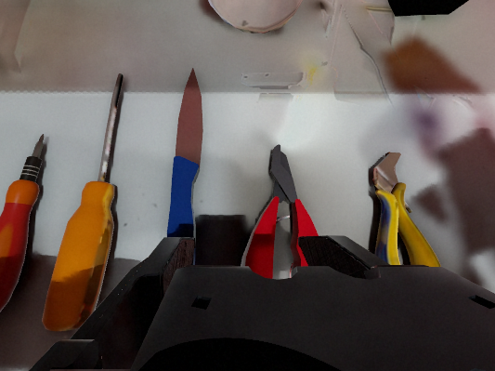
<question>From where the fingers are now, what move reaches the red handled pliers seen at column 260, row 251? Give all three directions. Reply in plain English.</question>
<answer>1.3 centimeters right, 1.3 centimeters down and 2.3 centimeters forward in the hand's frame.</answer>
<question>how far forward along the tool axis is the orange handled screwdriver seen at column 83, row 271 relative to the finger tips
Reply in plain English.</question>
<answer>About 1.0 centimeters, forward only.</answer>
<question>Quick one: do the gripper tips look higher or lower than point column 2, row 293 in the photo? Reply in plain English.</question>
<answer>In the photo, the gripper tips appear higher than point column 2, row 293.</answer>
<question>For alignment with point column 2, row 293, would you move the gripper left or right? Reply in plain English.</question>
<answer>Confirmed: left.</answer>
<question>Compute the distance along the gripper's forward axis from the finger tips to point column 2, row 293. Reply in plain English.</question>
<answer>Still 1.5 centimeters.</answer>
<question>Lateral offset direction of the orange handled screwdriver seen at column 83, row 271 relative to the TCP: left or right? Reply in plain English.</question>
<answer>From what I can see, left.</answer>
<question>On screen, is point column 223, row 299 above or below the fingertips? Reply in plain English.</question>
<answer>Point column 223, row 299 appears below the fingertips in the camera image.</answer>
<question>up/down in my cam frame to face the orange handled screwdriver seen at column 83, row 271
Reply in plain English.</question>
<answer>Go down.</answer>
